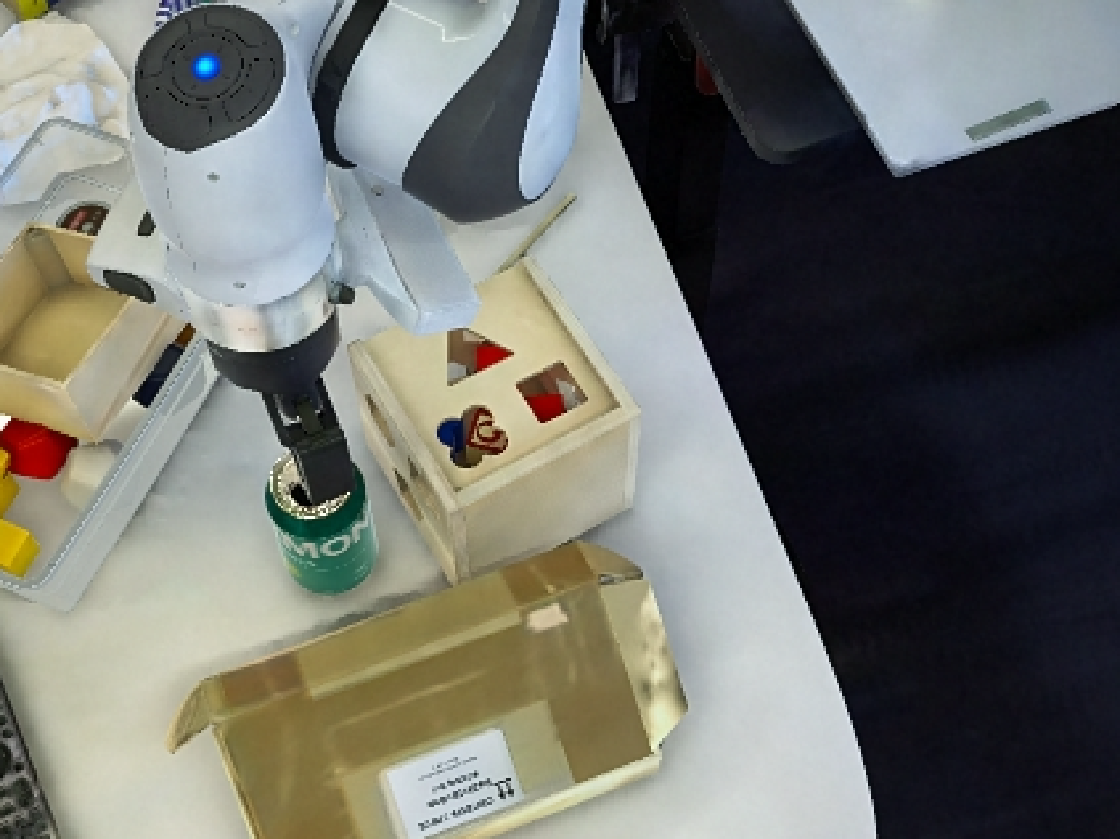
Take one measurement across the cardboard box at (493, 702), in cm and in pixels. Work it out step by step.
Physical size ~ 28.5 cm
Edges: (236, 801), (666, 636)
Apparent size = sqrt((666 - 236)**2 + (801 - 636)**2) = 461 px
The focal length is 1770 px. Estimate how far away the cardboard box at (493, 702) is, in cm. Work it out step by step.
Distance = focal length * physical size / apparent size = 1770 * 28.5 / 461 = 109.4 cm
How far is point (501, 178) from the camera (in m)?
0.818
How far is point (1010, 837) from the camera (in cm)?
186.5
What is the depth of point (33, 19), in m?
1.463
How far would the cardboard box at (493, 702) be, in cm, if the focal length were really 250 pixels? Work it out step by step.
Distance = focal length * physical size / apparent size = 250 * 28.5 / 461 = 15.5 cm
